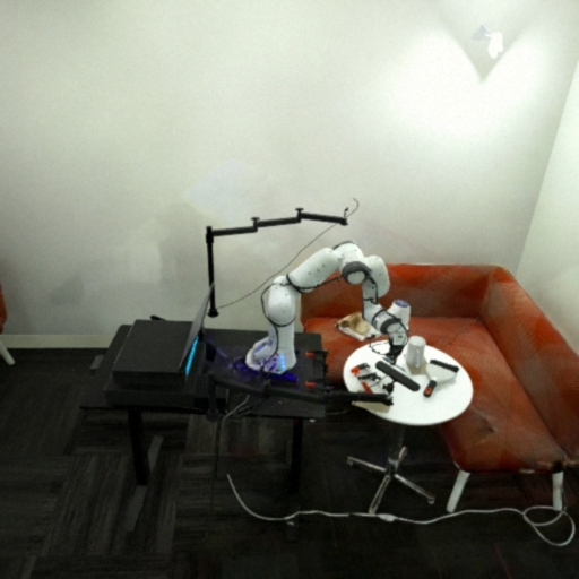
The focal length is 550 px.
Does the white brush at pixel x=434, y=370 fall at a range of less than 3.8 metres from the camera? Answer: yes
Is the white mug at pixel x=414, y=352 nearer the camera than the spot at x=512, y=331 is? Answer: yes
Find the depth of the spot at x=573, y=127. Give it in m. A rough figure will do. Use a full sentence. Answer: From the lens, the spot at x=573, y=127 is about 3.1 metres away.
